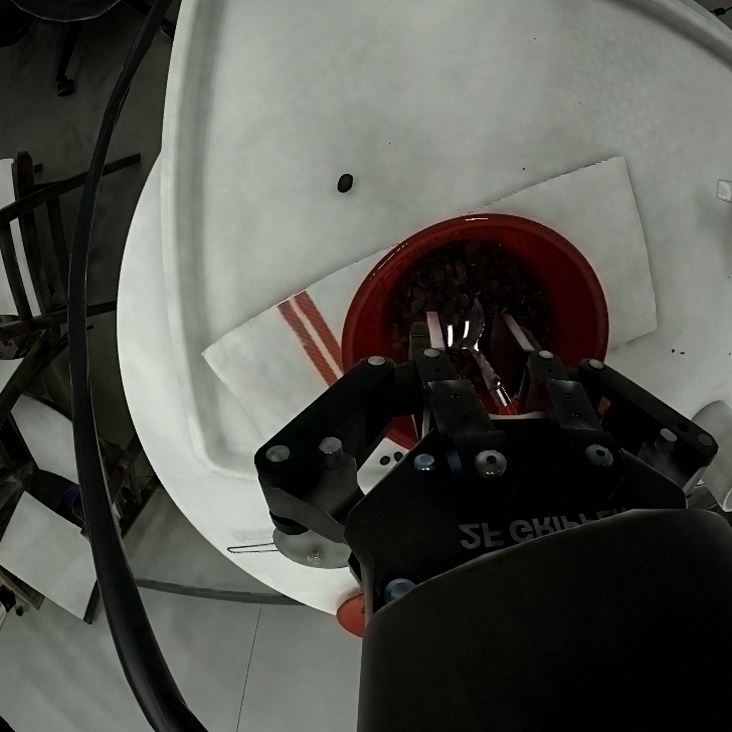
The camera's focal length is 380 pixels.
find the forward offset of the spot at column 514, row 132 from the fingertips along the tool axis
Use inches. The along-axis distance from the fingertips to the spot at column 514, row 132 works out to 3.7in.
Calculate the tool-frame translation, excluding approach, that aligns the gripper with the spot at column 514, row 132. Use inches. To center the spot at column 514, row 132 on the tool axis, the gripper moves 1.7in to the right and 3.9in up.
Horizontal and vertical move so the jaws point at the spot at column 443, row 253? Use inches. Relative to where the gripper currently aims, the spot at column 443, row 253 lies 0.1in to the left and 0.8in up.
